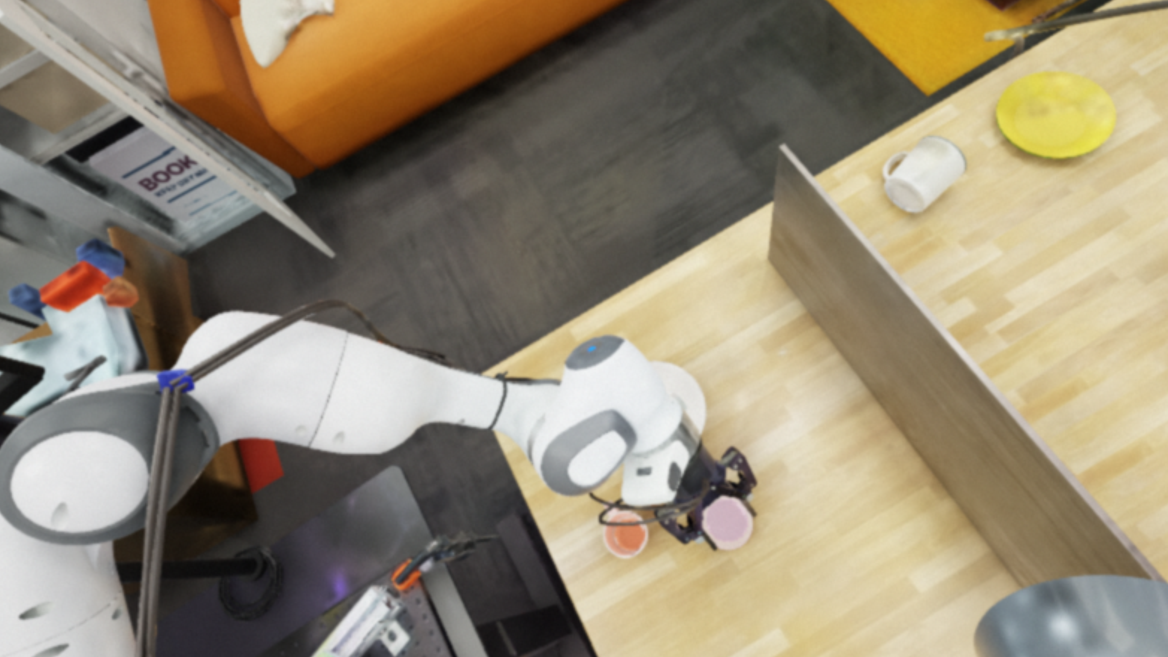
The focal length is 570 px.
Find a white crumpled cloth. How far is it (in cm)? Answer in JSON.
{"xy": [269, 55], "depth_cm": 178.6}
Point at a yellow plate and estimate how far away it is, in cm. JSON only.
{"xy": [1070, 115], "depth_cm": 93.1}
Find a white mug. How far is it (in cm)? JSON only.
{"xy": [911, 182], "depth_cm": 86.9}
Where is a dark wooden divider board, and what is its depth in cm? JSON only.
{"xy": [1005, 483], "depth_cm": 62.3}
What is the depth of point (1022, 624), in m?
0.383
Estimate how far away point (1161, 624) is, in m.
0.342
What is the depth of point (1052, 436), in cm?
79.0
